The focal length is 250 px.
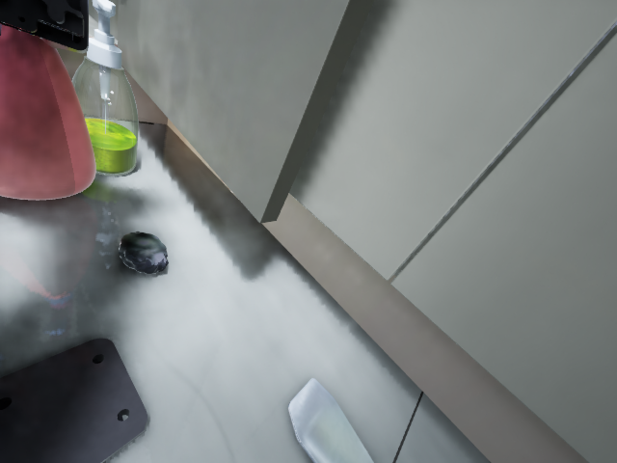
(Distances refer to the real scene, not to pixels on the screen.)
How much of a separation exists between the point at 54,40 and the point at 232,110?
0.102m

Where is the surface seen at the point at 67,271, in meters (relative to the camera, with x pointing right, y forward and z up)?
(-0.196, 0.205, -0.033)

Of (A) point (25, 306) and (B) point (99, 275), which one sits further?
(B) point (99, 275)

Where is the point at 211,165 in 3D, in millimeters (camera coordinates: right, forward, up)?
(-90, 234, 62)

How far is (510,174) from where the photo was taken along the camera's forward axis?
14.7cm

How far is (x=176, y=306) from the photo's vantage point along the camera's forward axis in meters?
0.221

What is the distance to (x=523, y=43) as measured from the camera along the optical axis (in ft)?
0.438

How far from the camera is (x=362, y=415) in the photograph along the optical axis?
216 millimetres

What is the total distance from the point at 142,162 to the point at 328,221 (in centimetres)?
30.1

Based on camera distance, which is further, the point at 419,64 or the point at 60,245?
the point at 60,245

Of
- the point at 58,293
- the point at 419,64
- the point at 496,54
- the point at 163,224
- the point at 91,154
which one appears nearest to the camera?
the point at 496,54

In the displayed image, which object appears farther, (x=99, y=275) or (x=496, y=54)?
(x=99, y=275)

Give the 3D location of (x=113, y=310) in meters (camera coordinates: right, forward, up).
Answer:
(-0.153, 0.197, -0.062)

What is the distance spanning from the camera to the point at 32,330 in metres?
0.167

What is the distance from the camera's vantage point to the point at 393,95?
0.585 ft

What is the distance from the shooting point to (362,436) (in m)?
0.203

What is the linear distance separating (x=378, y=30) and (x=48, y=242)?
31.5 cm

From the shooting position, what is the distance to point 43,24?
0.139 m

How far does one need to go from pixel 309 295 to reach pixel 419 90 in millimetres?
227

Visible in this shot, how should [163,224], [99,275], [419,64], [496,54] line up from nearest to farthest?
[496,54]
[419,64]
[99,275]
[163,224]

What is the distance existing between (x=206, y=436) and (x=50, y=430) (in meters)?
0.081

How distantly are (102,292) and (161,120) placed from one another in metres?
0.393

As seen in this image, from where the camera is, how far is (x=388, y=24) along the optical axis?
0.564 ft
